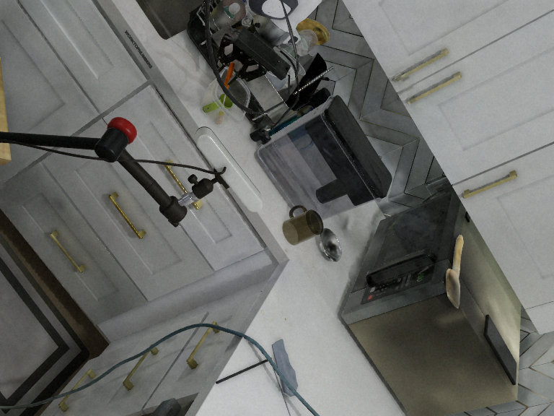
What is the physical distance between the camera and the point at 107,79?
1.634 metres

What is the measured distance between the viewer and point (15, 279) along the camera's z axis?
208.2 centimetres

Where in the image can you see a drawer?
[100, 273]

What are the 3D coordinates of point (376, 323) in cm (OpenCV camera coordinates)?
(26.7, 30.7, 171.1)

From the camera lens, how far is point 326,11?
1.997 metres

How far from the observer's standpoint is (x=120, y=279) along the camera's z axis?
1956 mm

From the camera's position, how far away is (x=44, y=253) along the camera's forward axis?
2.016 m

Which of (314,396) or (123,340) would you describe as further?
(123,340)

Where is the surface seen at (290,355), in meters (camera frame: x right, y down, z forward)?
(0.032, 0.354, 1.535)

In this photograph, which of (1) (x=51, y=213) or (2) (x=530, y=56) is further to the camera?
(1) (x=51, y=213)

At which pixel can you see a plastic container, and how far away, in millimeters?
(325,187), 1708 millimeters

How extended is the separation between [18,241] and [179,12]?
0.930 metres

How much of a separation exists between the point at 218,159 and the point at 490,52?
0.872 metres

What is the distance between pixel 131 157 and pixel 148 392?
0.704 meters

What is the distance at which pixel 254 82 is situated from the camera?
170.5cm

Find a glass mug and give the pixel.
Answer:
(301, 226)

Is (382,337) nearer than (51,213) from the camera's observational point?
Yes

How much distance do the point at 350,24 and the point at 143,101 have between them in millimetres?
741

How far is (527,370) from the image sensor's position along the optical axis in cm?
181.1

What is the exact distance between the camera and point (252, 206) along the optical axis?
1.099m
